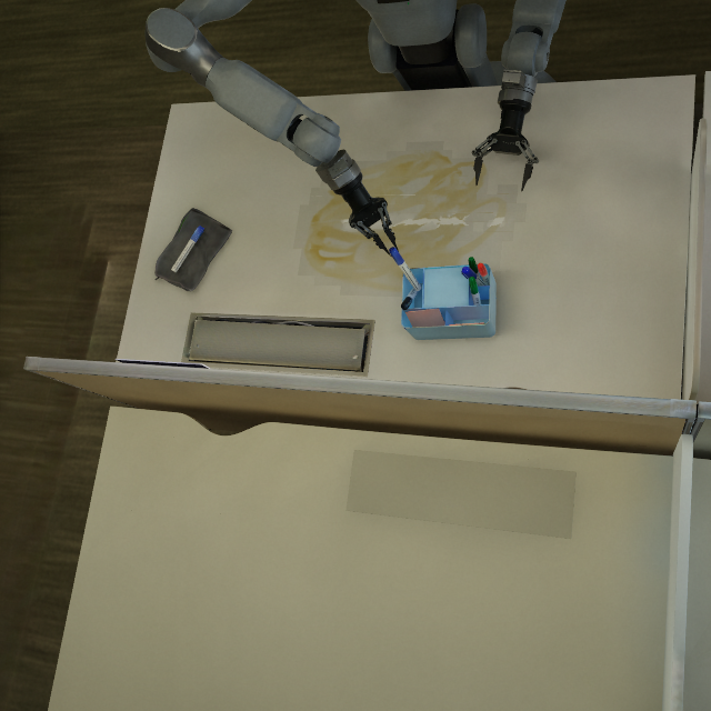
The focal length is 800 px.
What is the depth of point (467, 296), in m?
1.761
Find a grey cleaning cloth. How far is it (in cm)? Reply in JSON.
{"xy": [208, 244], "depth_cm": 210.8}
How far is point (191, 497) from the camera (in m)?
1.957
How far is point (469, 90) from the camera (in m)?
1.994
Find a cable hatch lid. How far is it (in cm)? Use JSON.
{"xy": [287, 344], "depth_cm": 196.7}
